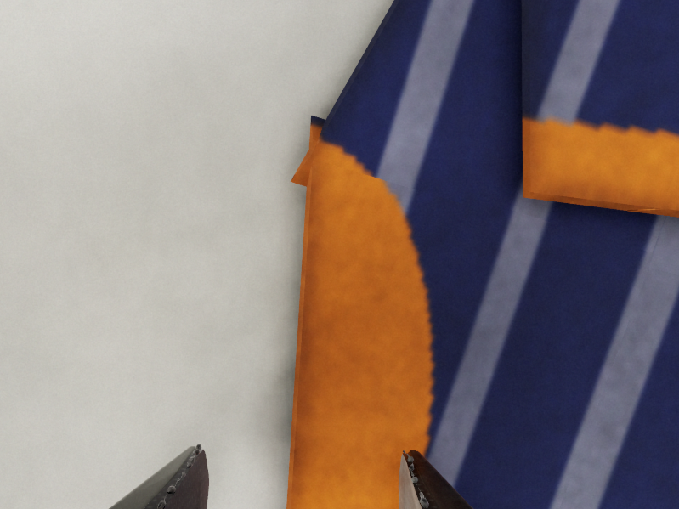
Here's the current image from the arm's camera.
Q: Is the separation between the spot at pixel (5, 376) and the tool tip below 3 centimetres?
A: No
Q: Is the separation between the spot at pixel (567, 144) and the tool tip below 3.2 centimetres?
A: No
